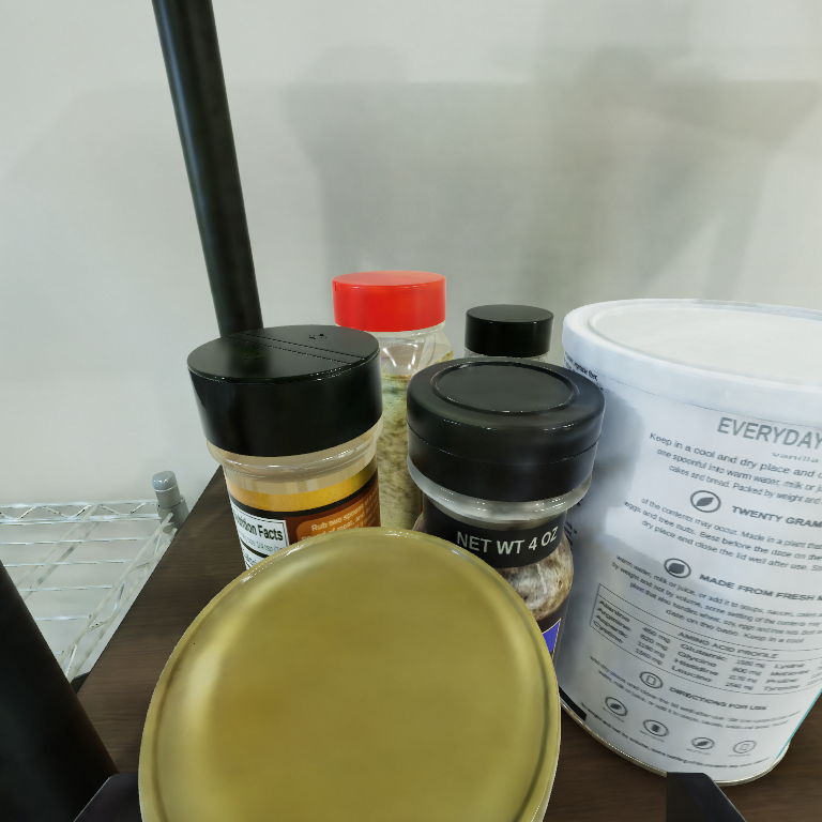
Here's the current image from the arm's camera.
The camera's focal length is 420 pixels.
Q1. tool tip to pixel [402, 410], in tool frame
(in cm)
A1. 0.3 centimeters left, then 7.2 centimeters up, then 11.2 centimeters forward

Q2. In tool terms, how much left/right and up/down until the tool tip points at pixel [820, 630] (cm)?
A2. 10.6 centimeters right, then 1.4 centimeters up

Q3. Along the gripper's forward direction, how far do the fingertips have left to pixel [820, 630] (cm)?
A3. Around 2.4 centimeters

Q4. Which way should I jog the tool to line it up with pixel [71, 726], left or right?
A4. Left

